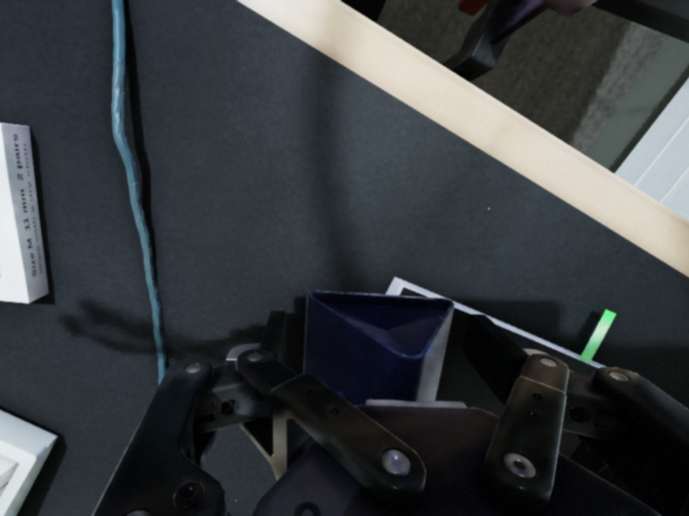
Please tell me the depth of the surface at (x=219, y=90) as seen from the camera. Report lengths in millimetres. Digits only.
146
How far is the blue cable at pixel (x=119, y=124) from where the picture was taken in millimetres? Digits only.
134
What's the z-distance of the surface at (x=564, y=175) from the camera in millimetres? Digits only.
176
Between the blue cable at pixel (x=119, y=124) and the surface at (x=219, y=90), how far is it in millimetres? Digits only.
46
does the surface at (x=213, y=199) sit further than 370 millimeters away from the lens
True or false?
False
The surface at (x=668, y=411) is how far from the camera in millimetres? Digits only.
98
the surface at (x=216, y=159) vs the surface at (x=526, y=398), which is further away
surface at (x=216, y=159)
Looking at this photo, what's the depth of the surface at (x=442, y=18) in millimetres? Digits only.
814
